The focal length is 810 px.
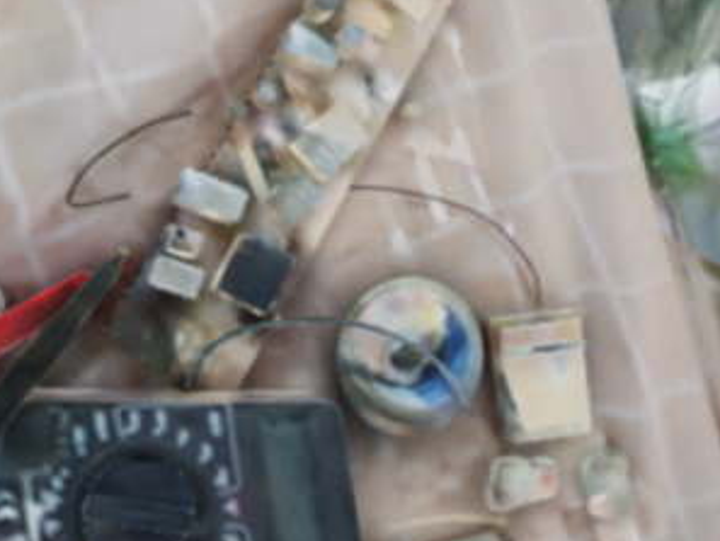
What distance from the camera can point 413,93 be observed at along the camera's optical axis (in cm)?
28.8

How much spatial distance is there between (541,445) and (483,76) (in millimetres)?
139

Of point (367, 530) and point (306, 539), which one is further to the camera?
point (367, 530)

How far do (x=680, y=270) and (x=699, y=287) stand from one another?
0.019 m

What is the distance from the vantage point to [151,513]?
0.708 feet

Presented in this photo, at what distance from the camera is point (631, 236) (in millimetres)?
316

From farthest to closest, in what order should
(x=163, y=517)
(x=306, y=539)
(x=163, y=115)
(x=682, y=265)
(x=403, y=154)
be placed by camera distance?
(x=682, y=265) > (x=403, y=154) > (x=163, y=115) > (x=306, y=539) > (x=163, y=517)

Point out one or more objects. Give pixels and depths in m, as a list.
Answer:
- long brown circuit board (299, 156): 0.265 m

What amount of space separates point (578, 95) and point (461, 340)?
0.110 metres

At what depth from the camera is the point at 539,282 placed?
302 millimetres

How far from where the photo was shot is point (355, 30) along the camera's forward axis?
0.258 meters

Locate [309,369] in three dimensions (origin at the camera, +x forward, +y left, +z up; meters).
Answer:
(0.272, 0.017, -0.033)

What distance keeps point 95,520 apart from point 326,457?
0.066 meters

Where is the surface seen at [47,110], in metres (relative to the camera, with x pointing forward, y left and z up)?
(0.248, 0.095, 0.049)

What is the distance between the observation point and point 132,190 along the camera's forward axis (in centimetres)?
25.5

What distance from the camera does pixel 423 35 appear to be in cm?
28.3

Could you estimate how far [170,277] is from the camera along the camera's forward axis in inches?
9.38
